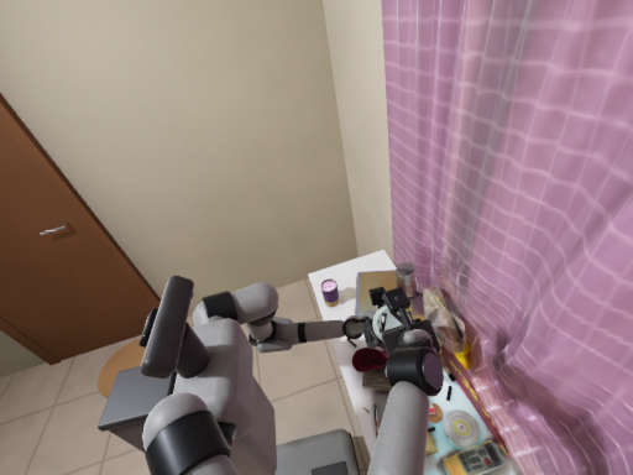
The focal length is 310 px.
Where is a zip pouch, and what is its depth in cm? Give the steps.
Pixel: (446, 330)
Edge pixels: (422, 290), (463, 349)
Apparent size = sqrt((463 - 422)**2 + (349 - 290)**2) = 72 px
Real size ~ 20.9 cm
Depth = focal length * real size / apparent size = 310 * 20.9 / 72 = 90.0 cm
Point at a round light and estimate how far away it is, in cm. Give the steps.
Pixel: (460, 434)
Edge pixels: (450, 440), (473, 416)
Apparent size = sqrt((473 - 450)**2 + (440 - 416)**2) = 33 px
Real size ~ 9.3 cm
Depth = focal length * real size / apparent size = 310 * 9.3 / 33 = 87.4 cm
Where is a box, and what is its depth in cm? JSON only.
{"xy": [464, 355], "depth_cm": 90.0}
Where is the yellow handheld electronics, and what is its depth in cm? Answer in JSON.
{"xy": [475, 460], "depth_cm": 76.9}
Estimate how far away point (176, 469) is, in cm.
34.6
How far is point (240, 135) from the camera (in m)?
1.689
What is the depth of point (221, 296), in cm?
70.3
